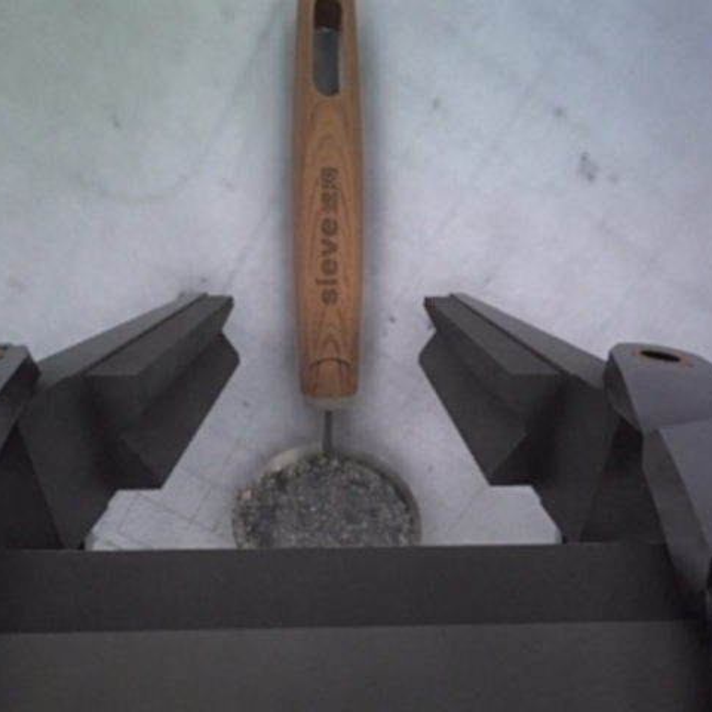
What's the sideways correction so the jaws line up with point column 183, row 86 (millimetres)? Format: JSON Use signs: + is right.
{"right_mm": -45}
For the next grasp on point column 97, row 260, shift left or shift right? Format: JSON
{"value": "left"}
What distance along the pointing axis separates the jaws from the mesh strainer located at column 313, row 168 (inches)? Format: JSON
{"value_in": 0.3}
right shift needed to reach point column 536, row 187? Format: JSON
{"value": true}
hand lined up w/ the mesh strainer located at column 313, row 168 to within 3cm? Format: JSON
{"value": false}
